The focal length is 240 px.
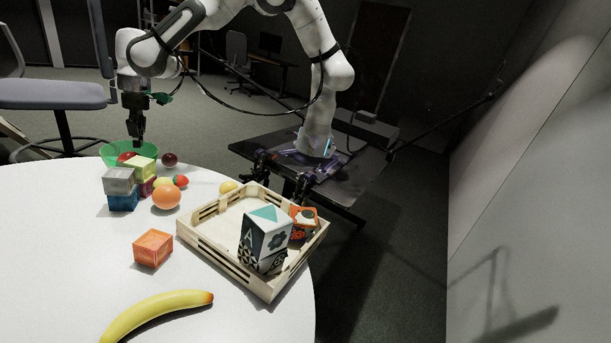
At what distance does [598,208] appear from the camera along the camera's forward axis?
74.4 cm

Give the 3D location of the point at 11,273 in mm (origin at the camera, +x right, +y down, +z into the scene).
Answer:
(-548, 191, 455)

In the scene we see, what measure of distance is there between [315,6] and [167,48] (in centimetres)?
46.1

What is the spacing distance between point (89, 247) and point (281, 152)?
72.0 cm

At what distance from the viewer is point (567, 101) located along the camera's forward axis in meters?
1.220

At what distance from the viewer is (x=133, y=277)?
49.9cm

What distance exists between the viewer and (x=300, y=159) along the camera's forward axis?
108.1cm

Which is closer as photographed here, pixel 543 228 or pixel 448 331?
pixel 543 228

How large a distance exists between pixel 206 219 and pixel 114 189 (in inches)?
9.04

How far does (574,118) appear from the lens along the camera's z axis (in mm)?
1087

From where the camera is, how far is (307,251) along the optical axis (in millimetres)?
623

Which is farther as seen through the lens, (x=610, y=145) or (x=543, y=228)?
(x=543, y=228)

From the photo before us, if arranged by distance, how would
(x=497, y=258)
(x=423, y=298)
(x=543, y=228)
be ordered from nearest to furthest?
(x=543, y=228), (x=497, y=258), (x=423, y=298)

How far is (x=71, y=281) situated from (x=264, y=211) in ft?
1.262

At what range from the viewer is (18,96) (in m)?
1.217

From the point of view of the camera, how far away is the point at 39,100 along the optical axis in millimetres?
1225

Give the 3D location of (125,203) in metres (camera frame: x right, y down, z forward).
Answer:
(-0.471, 0.084, 0.638)

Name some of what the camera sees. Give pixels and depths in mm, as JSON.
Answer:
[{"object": "orange cube", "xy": [151, 249], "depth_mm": 504}, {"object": "banana", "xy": [127, 321], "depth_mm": 402}, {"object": "swivel chair", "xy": [25, 90], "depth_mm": 1289}, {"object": "gray cube", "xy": [125, 178], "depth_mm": 601}]
